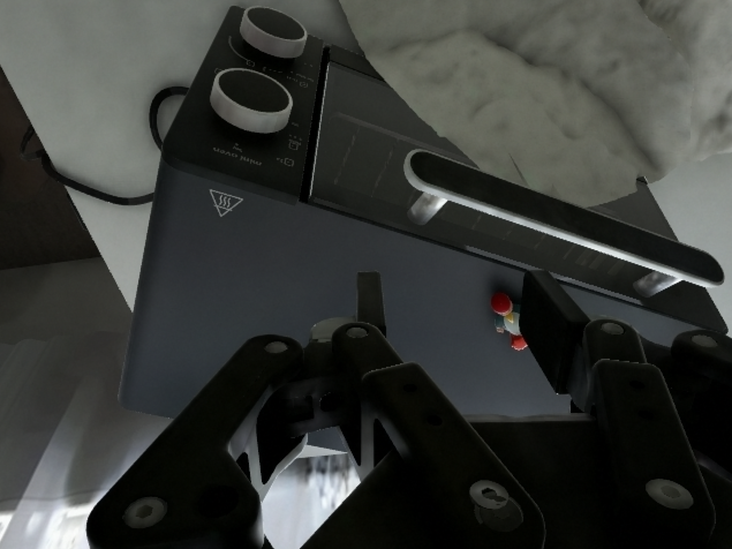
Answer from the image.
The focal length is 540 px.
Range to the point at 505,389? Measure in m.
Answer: ~0.369 m
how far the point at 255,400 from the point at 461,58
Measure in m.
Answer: ~0.355 m
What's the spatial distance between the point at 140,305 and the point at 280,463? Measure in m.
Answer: ~0.226 m
